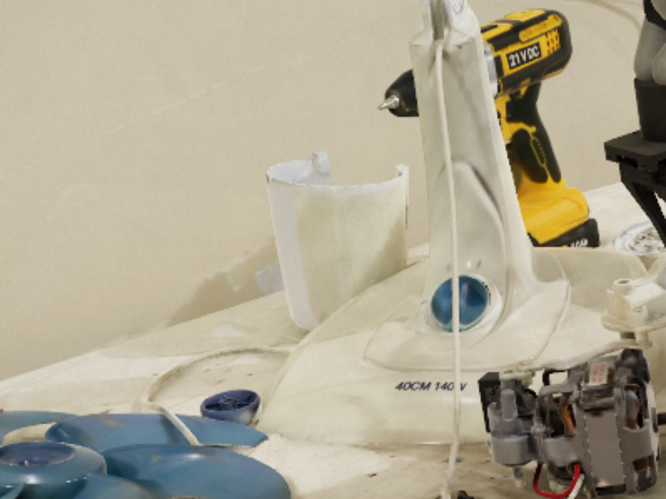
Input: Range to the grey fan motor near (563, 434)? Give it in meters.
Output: 2.03
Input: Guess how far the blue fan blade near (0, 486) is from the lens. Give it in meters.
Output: 2.08
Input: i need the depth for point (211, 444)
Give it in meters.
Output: 2.25
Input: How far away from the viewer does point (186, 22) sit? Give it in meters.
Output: 2.55
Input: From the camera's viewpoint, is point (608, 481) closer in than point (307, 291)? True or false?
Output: True.
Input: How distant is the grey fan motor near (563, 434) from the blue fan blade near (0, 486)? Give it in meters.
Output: 0.40
